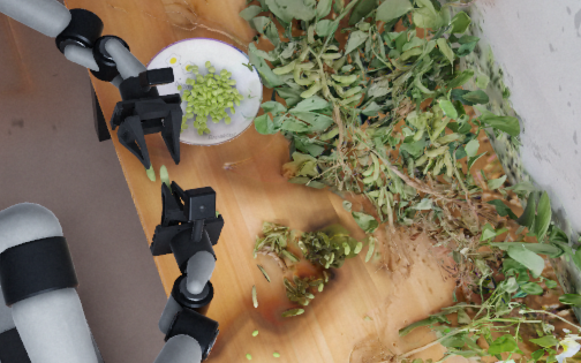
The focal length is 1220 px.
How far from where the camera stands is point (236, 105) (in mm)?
2046

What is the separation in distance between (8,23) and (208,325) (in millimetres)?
1529

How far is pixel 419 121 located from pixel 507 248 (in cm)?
24.9

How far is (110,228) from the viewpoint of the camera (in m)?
2.748

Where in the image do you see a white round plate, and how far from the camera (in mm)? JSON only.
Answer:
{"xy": [221, 130], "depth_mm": 2026}

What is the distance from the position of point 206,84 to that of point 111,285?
79.8 centimetres

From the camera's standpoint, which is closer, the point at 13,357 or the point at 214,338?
the point at 214,338

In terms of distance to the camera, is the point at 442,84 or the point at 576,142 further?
the point at 442,84

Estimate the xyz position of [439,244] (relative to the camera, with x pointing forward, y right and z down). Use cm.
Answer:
(193.7, 23.7, 10.1)

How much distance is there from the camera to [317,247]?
1.964m

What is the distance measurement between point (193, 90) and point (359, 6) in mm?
346

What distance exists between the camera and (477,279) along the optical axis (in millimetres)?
1881

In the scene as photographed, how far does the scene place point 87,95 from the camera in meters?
2.885

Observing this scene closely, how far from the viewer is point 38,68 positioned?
9.524ft

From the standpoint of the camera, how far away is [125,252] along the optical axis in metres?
2.726

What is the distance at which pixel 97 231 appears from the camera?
2742mm

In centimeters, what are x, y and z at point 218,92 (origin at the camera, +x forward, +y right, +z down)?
(204.5, -12.1, -14.9)

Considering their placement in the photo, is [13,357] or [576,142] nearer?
[576,142]
